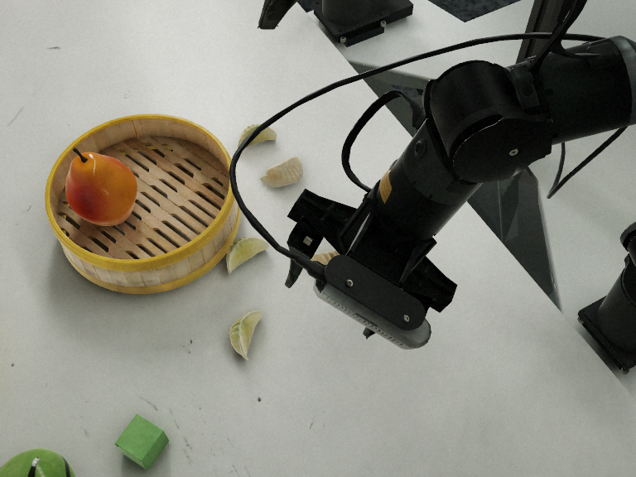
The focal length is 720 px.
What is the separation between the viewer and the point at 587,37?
485 millimetres

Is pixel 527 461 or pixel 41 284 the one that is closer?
pixel 527 461

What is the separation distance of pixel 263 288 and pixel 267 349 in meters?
0.076

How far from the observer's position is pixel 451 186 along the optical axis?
0.470m

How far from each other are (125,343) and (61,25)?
1.784 ft

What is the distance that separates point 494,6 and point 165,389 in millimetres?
1859

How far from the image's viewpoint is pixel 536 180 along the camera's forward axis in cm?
95.0

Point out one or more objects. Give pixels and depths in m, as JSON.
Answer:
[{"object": "green cube", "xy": [144, 445], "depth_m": 0.698}, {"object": "bamboo steamer", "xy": [202, 144], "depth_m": 0.906}, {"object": "orange pear", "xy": [104, 187], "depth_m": 0.794}]

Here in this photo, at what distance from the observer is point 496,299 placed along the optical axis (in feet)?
2.708

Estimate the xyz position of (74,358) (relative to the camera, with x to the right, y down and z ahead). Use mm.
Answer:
(-264, 130, 784)

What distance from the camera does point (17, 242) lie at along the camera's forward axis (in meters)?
0.866

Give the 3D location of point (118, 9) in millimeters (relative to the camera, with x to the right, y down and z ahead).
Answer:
(-302, -347, 1096)

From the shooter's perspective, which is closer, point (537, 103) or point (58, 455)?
point (537, 103)

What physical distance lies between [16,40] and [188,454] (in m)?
0.679

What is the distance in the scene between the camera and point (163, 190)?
875 mm

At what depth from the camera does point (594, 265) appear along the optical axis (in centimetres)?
87.7

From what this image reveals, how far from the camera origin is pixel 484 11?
87.74 inches

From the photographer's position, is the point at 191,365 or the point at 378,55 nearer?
the point at 191,365
